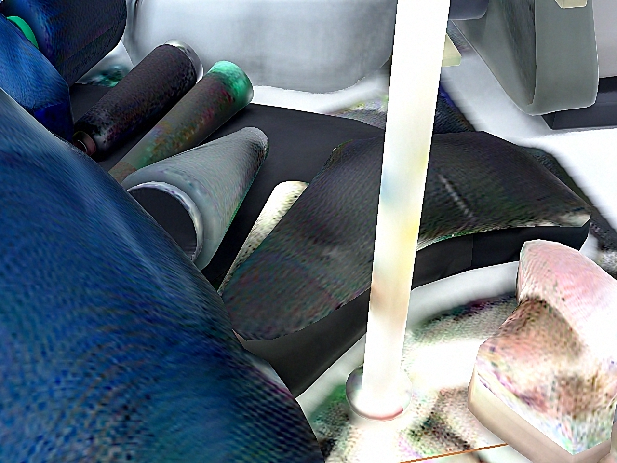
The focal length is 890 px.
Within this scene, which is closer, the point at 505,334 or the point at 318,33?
the point at 505,334

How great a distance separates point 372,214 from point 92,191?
0.14 metres

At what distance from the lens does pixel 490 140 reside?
52.4 centimetres

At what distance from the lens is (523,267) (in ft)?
1.42

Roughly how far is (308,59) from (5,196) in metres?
0.28

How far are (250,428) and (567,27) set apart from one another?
290 millimetres

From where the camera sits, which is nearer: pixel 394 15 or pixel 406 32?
pixel 406 32

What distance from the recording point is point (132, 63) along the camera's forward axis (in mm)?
604

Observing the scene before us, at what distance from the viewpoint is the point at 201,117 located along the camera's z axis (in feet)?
1.71

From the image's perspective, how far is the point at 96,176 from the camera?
0.40 meters

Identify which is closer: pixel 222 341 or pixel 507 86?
pixel 222 341

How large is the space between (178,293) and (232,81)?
205mm

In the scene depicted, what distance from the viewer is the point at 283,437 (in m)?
0.35

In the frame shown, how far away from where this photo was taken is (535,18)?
0.49 m

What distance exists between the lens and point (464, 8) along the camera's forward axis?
570 millimetres

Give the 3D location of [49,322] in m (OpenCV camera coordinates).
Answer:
(-0.092, 0.033, 0.318)

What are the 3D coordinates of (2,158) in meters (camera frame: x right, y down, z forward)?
(-0.116, -0.028, 0.339)

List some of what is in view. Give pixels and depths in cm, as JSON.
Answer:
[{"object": "dark thread cone", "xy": [164, 66], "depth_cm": 54.4}, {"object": "thread stand", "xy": [395, 255], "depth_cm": 33.4}]
